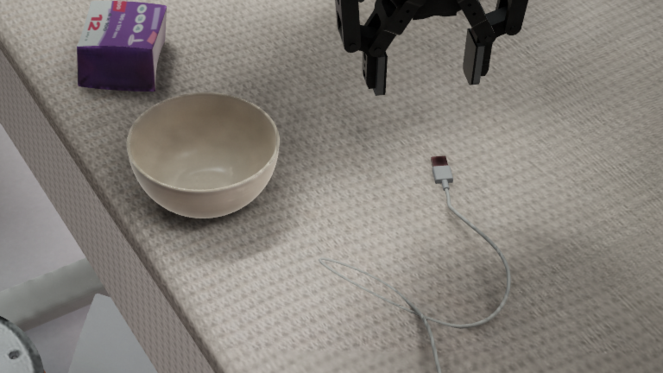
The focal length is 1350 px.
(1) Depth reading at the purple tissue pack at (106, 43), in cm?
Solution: 112.7 cm.
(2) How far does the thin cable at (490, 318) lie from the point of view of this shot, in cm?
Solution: 96.1 cm.
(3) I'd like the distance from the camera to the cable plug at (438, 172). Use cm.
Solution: 107.7 cm.
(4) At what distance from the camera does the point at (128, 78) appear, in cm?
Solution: 114.2 cm.
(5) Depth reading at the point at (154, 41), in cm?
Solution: 113.4 cm.
